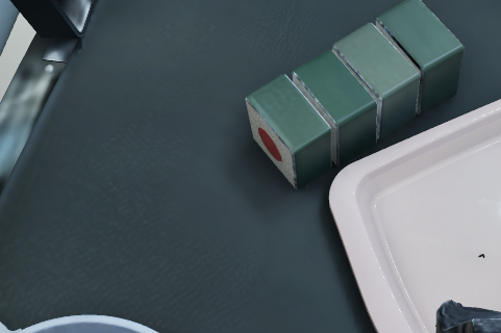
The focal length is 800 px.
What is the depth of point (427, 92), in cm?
36.5
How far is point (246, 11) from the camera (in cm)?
42.7
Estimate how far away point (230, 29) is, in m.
0.424
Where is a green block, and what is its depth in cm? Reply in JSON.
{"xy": [295, 142], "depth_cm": 34.5}
